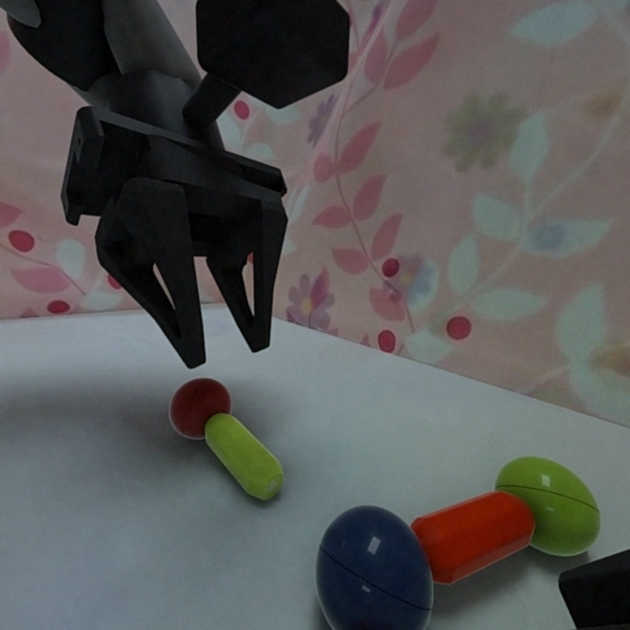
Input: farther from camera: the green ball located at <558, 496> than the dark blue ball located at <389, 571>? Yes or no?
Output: Yes
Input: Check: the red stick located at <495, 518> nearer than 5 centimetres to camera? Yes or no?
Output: No
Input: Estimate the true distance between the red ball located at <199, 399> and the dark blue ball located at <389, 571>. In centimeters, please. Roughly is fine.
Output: Approximately 12 centimetres.
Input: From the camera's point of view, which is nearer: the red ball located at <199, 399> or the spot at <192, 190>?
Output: the spot at <192, 190>
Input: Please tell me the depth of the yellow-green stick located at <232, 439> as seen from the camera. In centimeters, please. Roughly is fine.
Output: 15 centimetres or so.
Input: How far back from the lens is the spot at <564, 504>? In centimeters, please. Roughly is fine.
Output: It's 11 centimetres away.
